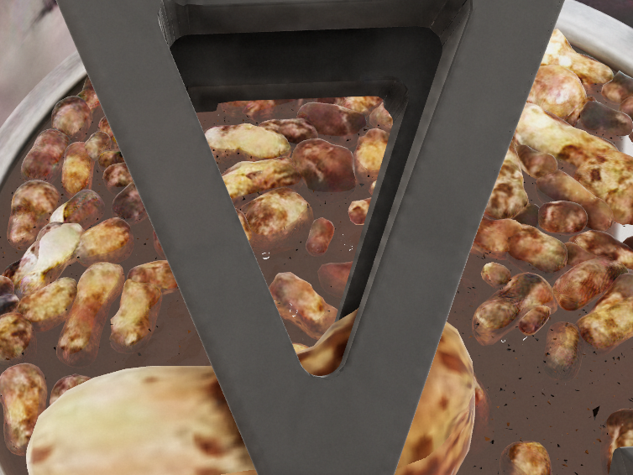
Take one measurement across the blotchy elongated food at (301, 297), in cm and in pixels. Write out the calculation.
Physical span: about 3.5 cm
Edge pixels: (273, 282), (323, 308)
Apparent span = sqrt((323 - 273)^2 + (308 - 282)^2) = 56 px
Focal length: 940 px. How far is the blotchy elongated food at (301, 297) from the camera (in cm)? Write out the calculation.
Distance from the camera = focal length * physical span / apparent span = 940 * 3.5 / 56 = 58.8 cm
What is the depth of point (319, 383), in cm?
11.3
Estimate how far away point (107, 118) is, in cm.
11.1
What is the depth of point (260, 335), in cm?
11.3
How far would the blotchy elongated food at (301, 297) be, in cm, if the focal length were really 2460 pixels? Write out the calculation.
Distance from the camera = focal length * physical span / apparent span = 2460 * 3.5 / 56 = 153.8 cm
